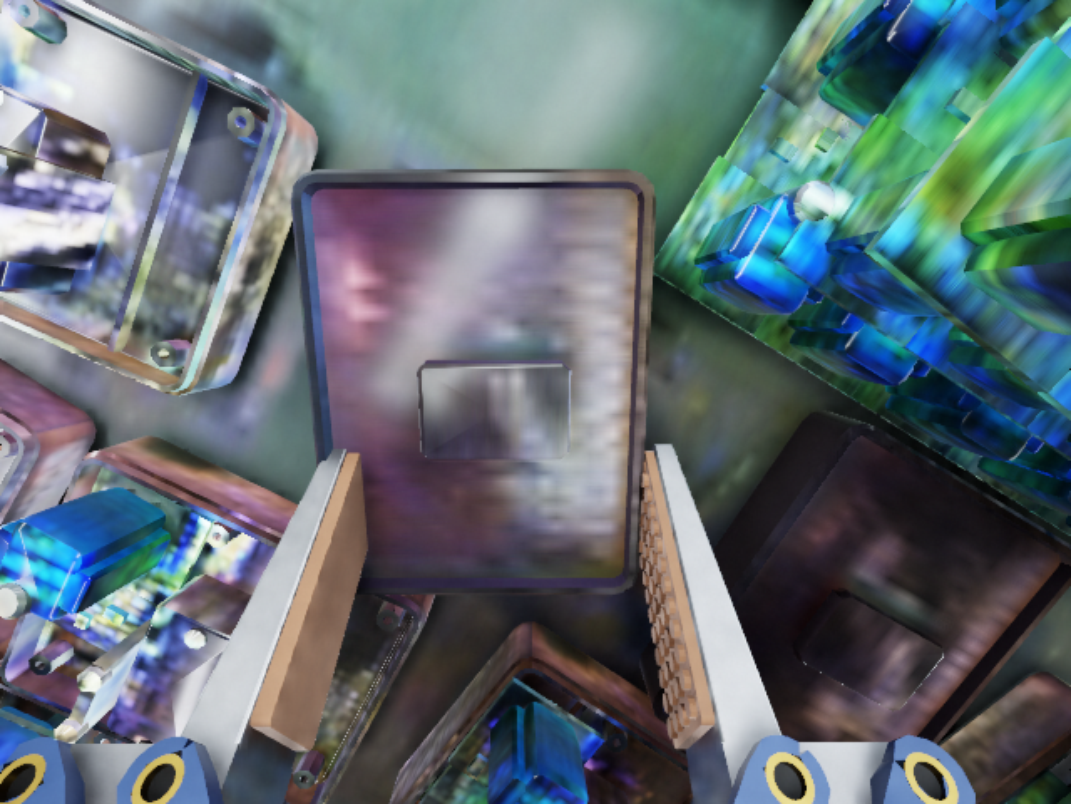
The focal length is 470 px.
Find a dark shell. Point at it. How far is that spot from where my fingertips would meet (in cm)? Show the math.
Where the fingertips would meet: at (503, 453), depth ≈ 12.1 cm
Dark shell: at (452, 365), depth ≈ 10.0 cm
Forward = object depth - fingertip depth = 10.0 - 12.1 = -2.1 cm
Right of the fingertips ≈ -0.9 cm
Down from the fingertips ≈ -2.1 cm
Total distance = √(forward² + right² + down²) = √((-2.1)² + (-0.9)² + (-2.1)²) = 3.1 cm
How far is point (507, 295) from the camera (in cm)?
10.1
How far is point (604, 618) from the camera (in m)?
0.144
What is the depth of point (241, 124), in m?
0.105
